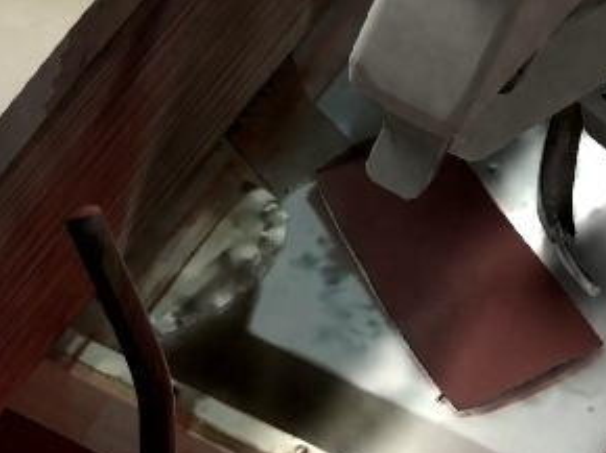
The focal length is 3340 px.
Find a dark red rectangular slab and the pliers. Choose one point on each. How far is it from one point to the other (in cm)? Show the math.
Dark red rectangular slab: at (519, 318), depth ≈ 123.3 cm
Pliers: at (561, 232), depth ≈ 125.1 cm
Offset in the image plane ≈ 3.5 cm
Depth offset = 125.1 − 123.3 = 1.8 cm
Straight-line distance = √(offset in the image plane² + depth offset²) = √(3.5² + 1.8²) = 3.9 cm
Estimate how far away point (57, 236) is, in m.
1.133
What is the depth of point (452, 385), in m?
1.221
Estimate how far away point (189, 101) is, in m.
1.182
